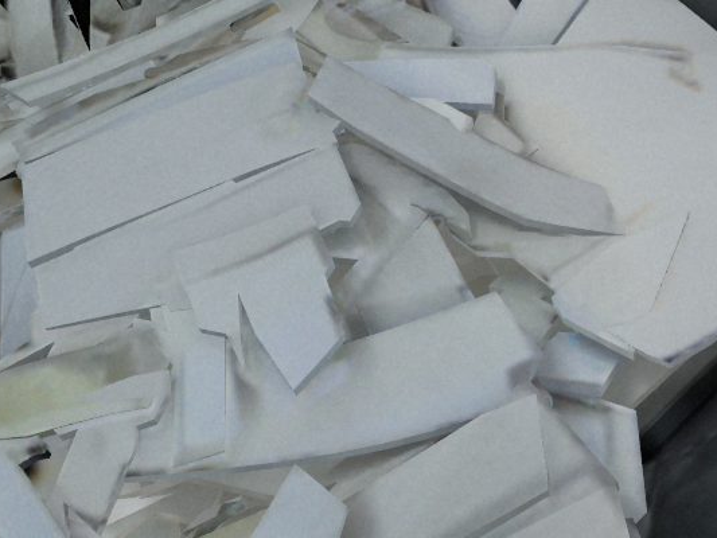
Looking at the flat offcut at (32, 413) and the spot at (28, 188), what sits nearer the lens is the flat offcut at (32, 413).
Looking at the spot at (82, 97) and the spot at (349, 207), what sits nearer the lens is the spot at (349, 207).
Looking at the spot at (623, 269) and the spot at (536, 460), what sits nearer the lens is the spot at (536, 460).
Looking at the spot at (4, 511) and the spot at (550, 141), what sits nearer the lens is the spot at (4, 511).
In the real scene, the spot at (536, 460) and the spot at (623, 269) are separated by 0.069 m, point to point.
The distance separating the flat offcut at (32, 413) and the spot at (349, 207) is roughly 0.107 m.
